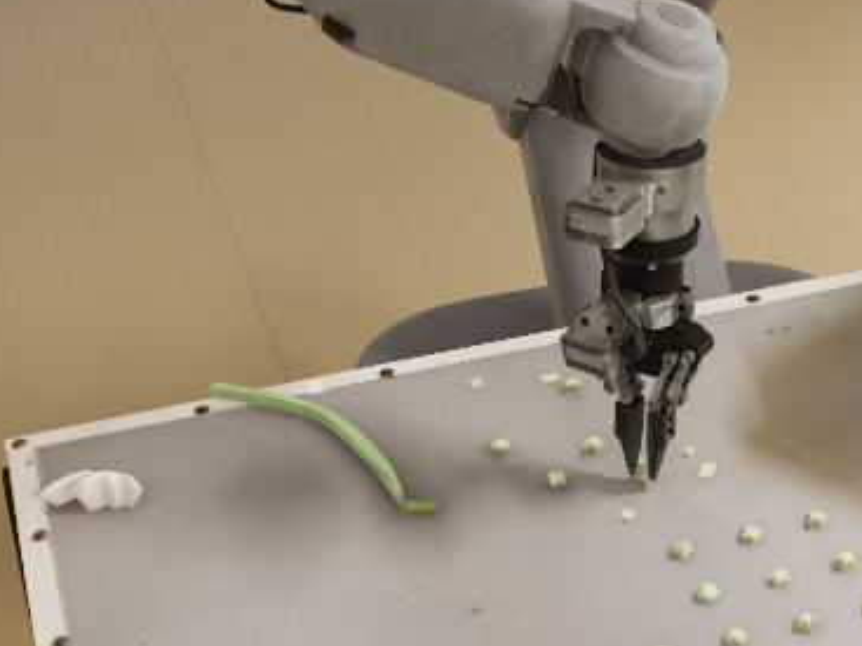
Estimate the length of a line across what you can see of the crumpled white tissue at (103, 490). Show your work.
Actual span ≈ 6.9 cm
Opposite edges: (47, 486), (140, 493)
Span in pixels = √((140 - 47)² + (493 - 486)²) = 93 px
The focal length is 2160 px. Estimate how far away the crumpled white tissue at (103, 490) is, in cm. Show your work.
Distance from the camera = focal length · actual span / span in pixels = 2160 · 6.9 / 93 = 160.3 cm
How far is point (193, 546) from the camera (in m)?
1.51
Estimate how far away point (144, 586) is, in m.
1.48
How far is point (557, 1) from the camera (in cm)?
138.5
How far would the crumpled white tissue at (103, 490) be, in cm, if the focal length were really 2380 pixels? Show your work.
Distance from the camera = focal length · actual span / span in pixels = 2380 · 6.9 / 93 = 176.6 cm
